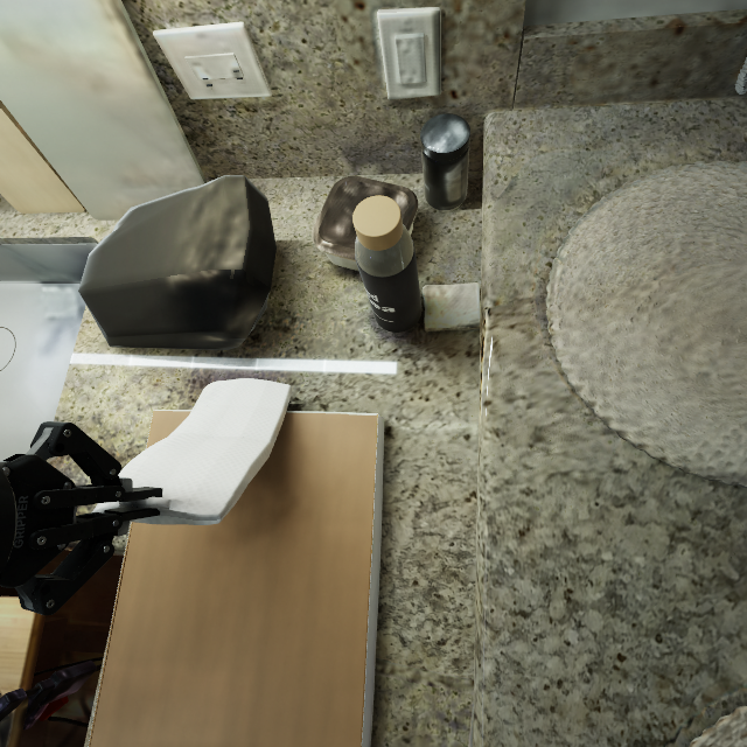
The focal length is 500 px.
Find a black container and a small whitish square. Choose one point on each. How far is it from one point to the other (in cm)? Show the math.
Black container: pixel (195, 248), depth ~ 64.5 cm
Small whitish square: pixel (439, 307), depth ~ 71.5 cm
Difference across the image ~ 33.1 cm
Depth difference = 71.5 - 64.5 = 7.0 cm
Distance = sqrt(difference across the image**2 + depth difference**2) = sqrt(33.1**2 + 7.0**2) = 33.8 cm
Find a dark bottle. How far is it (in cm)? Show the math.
Pixel: (383, 276)
Edge pixels: (365, 288), (417, 274)
Apparent size = sqrt((417 - 365)**2 + (288 - 274)**2) = 54 px
Physical size ~ 6.7 cm
Depth = focal length * physical size / apparent size = 500 * 6.7 / 54 = 62.0 cm
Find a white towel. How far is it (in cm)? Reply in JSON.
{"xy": [250, 406], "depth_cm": 62.7}
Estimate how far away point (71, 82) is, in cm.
64.3
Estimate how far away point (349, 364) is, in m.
0.720
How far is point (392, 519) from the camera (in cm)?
64.4
